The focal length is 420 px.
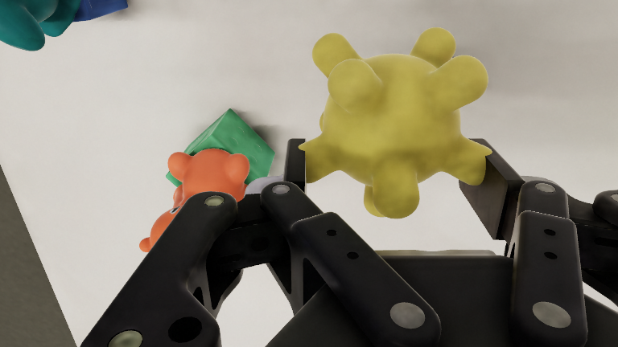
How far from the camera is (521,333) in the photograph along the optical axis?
2.89 inches

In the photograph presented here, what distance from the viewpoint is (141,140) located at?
0.36m

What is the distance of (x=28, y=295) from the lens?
159.6 centimetres

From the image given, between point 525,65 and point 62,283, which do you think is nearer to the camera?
point 525,65

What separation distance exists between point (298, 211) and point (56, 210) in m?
0.39

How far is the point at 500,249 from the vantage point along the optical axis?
38.7 cm

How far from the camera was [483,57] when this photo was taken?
0.999 ft

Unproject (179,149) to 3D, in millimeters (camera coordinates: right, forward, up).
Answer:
(-111, 365, 21)

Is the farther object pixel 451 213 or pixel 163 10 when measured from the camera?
pixel 451 213

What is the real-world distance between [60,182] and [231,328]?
234mm

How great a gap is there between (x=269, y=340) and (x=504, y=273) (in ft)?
1.41

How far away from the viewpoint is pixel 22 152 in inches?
15.01

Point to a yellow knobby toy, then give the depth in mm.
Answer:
(396, 107), 133 mm

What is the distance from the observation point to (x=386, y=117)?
0.13 m

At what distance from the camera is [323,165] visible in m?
0.15

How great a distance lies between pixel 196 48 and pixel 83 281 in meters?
0.30

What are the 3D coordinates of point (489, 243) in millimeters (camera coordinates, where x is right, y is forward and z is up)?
(164, 385, -64)
